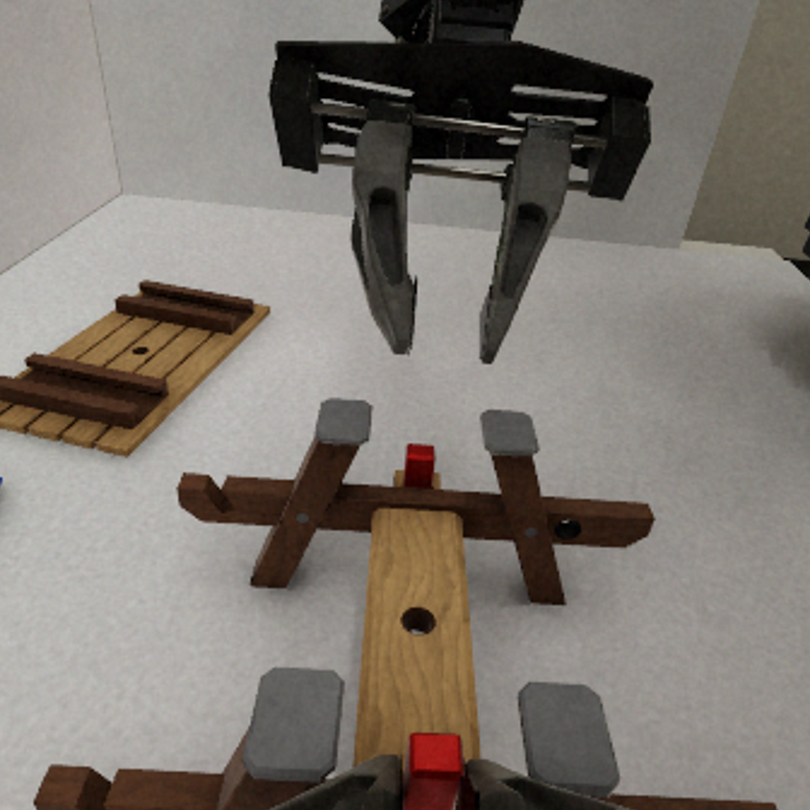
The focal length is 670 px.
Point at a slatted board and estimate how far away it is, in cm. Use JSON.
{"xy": [119, 353], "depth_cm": 43.6}
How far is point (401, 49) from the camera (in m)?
0.257
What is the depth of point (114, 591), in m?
0.285
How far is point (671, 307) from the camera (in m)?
0.582
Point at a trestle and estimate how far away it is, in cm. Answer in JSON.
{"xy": [302, 497], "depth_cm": 26.3}
